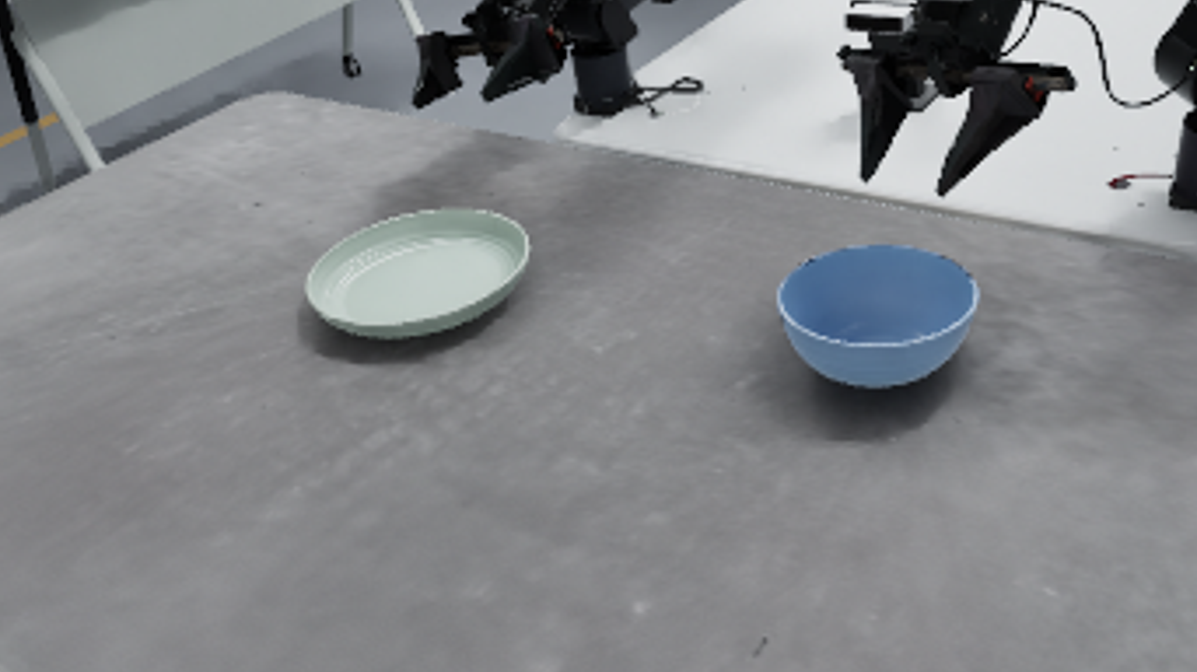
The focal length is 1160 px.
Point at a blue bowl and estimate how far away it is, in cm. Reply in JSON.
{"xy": [929, 306], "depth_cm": 84.3}
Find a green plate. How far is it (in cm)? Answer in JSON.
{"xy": [418, 253], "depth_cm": 107.8}
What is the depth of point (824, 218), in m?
1.018
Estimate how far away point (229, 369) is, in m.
0.974
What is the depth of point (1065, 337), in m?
0.823
